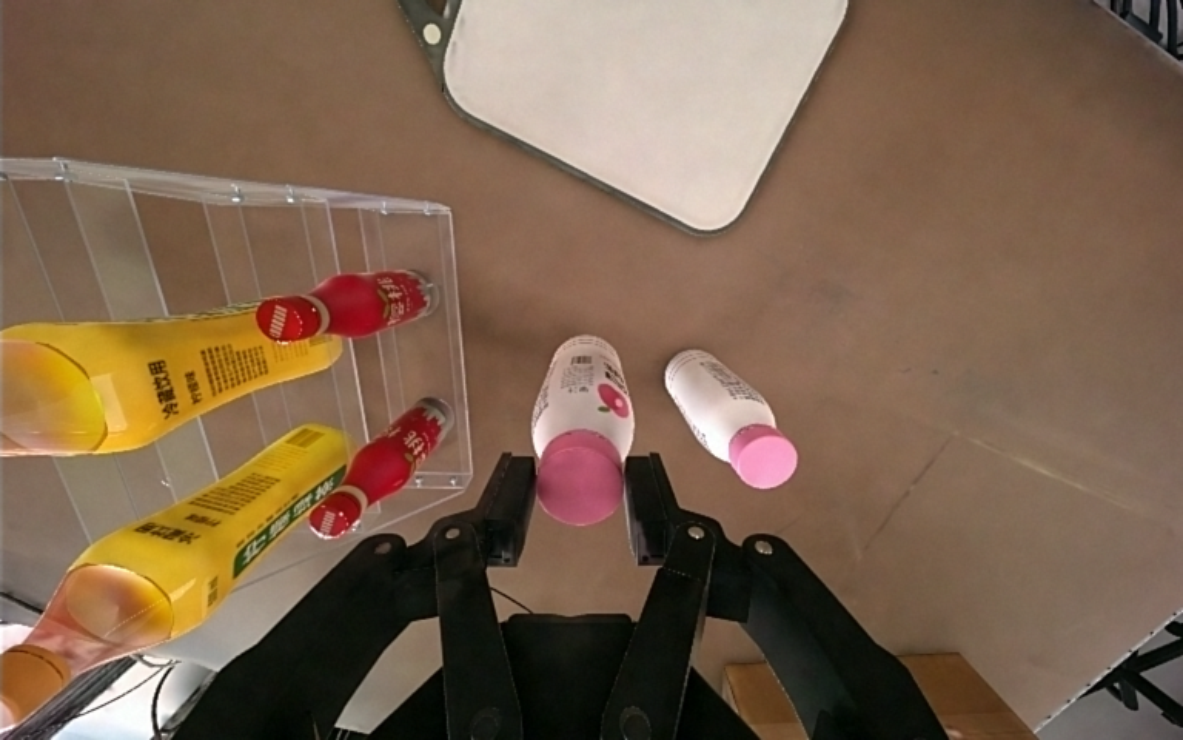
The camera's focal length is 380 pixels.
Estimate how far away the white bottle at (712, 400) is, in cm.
30.8
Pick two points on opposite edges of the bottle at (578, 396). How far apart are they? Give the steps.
Actual size ≈ 5.2 cm
Edge pixels: (539, 395), (629, 398)
Apparent size = sqrt((629 - 539)^2 + (398 - 395)^2) = 90 px
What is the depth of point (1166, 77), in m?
0.34
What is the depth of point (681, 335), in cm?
41.9
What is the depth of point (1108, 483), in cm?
47.4
